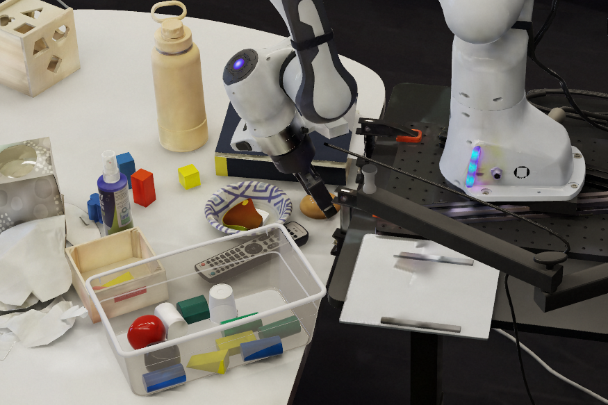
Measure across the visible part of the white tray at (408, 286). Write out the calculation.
Actual size ≈ 21.4 cm
Edge pixels: (351, 277), (495, 295)
Size in the image = sqrt((495 - 351)^2 + (295 - 277)^2) = 145 px
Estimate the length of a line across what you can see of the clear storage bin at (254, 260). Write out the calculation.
Actual size ≈ 34.1 cm
Edge pixels: (107, 339), (316, 273)
Size in the image = sqrt((316 - 107)^2 + (339 - 273)^2) = 219 px
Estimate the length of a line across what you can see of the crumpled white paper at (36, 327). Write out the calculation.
Actual size ≈ 6.3 cm
Edge pixels: (30, 309), (42, 345)
Size in the image = sqrt((42 - 30)^2 + (345 - 309)^2) = 38 px
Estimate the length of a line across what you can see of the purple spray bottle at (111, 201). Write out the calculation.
Actual size ≈ 5.0 cm
Edge pixels: (100, 203), (129, 199)
Size in the image = sqrt((129 - 100)^2 + (203 - 199)^2) = 29 px
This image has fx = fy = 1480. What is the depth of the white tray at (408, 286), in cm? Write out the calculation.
Depth = focal length * actual size / size in the image = 1480 * 21.4 / 145 = 218.4 cm
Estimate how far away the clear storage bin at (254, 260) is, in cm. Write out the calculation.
Depth = focal length * actual size / size in the image = 1480 * 34.1 / 219 = 230.4 cm
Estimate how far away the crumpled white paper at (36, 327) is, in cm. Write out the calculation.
Depth = focal length * actual size / size in the image = 1480 * 6.3 / 38 = 245.4 cm
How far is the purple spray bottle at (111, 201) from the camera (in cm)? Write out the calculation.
Depth = focal length * actual size / size in the image = 1480 * 5.0 / 29 = 255.2 cm
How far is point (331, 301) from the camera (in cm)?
218.4
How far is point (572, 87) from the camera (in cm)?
423.8
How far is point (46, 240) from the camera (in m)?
2.419
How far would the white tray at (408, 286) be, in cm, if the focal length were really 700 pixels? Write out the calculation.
Depth = focal length * actual size / size in the image = 700 * 21.4 / 145 = 103.3 cm
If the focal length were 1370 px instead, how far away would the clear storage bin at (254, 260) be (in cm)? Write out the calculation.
Depth = focal length * actual size / size in the image = 1370 * 34.1 / 219 = 213.3 cm
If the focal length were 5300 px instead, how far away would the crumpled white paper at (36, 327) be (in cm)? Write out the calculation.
Depth = focal length * actual size / size in the image = 5300 * 6.3 / 38 = 878.7 cm
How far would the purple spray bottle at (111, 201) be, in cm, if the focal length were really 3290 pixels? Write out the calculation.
Depth = focal length * actual size / size in the image = 3290 * 5.0 / 29 = 567.2 cm
